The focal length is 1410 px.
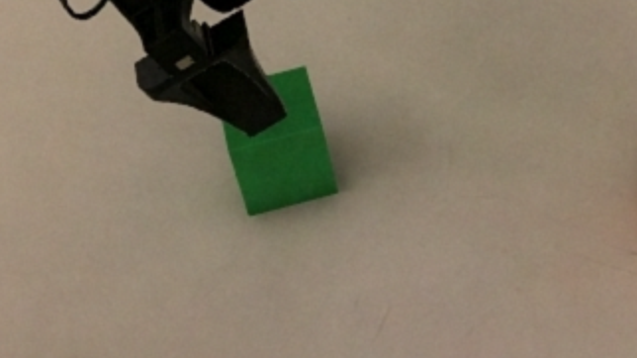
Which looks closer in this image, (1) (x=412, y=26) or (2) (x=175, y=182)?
(2) (x=175, y=182)

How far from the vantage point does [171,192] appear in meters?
0.78

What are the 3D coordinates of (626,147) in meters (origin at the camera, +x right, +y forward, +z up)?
(0.163, 0.742, 0.017)

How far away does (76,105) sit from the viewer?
0.84 metres

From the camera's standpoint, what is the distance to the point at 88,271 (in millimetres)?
750

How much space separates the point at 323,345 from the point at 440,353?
2.27 inches

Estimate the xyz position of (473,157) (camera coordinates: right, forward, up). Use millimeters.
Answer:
(83, 757, 12)

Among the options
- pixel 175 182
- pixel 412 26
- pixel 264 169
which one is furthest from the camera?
pixel 412 26

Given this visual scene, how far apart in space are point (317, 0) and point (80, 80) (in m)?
0.15

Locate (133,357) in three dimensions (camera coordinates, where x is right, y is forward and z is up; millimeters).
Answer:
(-90, 706, -87)

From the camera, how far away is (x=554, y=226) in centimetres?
71.4

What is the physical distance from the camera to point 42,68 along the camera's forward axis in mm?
873

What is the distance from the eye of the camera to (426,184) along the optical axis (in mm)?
750

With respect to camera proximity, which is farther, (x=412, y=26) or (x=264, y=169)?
(x=412, y=26)

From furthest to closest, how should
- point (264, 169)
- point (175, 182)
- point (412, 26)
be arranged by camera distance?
point (412, 26) → point (175, 182) → point (264, 169)

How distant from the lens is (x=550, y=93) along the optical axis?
0.78m

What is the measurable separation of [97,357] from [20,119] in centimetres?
19.3

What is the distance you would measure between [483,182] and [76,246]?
21.9 cm

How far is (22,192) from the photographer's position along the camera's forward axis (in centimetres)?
80.0

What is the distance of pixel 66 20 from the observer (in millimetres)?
902

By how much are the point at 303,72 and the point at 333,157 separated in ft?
0.17

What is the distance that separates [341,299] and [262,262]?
0.05 m
